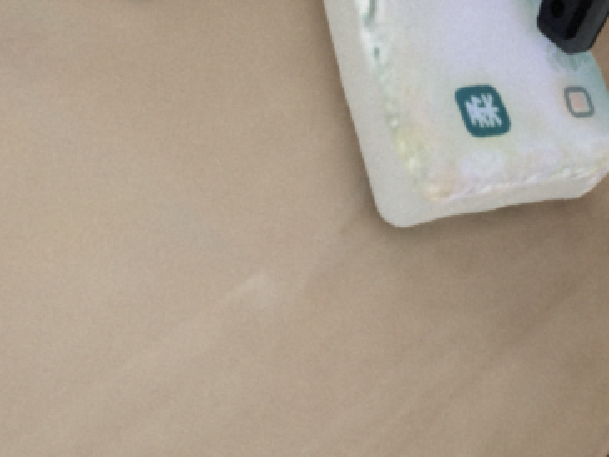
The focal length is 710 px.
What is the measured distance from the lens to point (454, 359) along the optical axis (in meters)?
0.25

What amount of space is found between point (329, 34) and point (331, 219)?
80 millimetres

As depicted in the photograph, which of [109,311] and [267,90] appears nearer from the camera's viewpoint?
[109,311]

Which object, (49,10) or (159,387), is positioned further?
(49,10)

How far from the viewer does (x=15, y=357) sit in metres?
0.20

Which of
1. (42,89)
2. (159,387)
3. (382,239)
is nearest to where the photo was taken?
(159,387)

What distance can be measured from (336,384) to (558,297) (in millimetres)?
102

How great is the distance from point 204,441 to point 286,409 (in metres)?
0.03

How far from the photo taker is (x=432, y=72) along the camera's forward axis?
23.3 cm

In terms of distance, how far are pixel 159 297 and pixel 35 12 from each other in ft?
0.35

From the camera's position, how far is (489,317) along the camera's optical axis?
259 mm

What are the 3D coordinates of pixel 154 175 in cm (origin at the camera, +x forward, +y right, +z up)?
(23.3, -4.9, 1.7)

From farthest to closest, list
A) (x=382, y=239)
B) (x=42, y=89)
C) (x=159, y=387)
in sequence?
(x=382, y=239), (x=42, y=89), (x=159, y=387)

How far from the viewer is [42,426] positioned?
194 mm

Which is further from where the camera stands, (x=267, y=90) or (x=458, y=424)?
(x=267, y=90)

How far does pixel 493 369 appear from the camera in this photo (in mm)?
251

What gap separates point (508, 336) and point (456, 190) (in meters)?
0.07

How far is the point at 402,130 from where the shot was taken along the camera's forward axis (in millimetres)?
230

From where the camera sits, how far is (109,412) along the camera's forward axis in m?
0.20

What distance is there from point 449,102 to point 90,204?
0.391 feet

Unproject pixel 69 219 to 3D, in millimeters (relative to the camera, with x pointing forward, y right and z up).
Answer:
(218, -72, 3)

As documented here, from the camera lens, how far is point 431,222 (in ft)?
0.87

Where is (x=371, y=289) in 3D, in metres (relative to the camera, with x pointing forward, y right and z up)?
(0.246, 0.023, -0.021)
